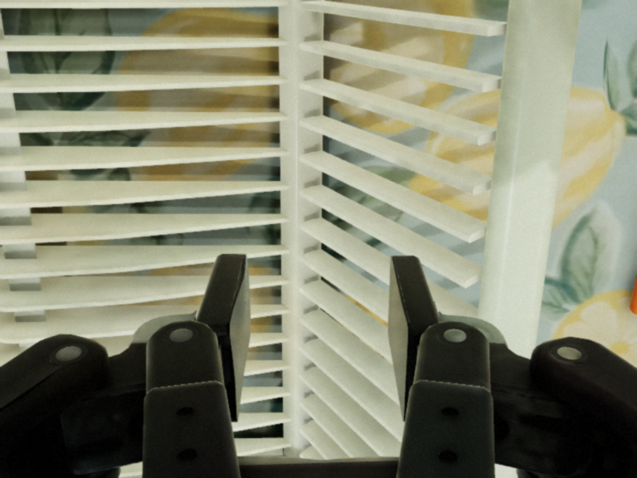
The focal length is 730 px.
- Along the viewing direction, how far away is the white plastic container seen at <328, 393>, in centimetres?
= 32
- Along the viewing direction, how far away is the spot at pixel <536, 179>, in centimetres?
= 21
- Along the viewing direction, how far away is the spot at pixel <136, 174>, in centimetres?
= 32
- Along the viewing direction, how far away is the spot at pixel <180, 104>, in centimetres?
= 31
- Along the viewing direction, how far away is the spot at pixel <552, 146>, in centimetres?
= 21
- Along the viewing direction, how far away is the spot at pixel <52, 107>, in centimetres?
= 31
